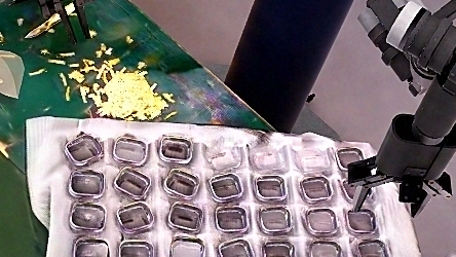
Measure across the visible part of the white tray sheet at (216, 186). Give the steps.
Physical size ≈ 55.9 cm
Endpoints: (27, 186), (396, 186)
Apparent size = 396 - 27 = 369 px
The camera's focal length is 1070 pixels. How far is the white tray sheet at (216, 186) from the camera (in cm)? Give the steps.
Distance = focal length * physical size / apparent size = 1070 * 55.9 / 369 = 162.1 cm
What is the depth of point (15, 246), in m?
1.45
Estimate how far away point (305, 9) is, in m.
1.97
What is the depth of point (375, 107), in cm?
276.5
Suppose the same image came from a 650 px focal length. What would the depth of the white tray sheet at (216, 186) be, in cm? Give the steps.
Distance = focal length * physical size / apparent size = 650 * 55.9 / 369 = 98.5 cm
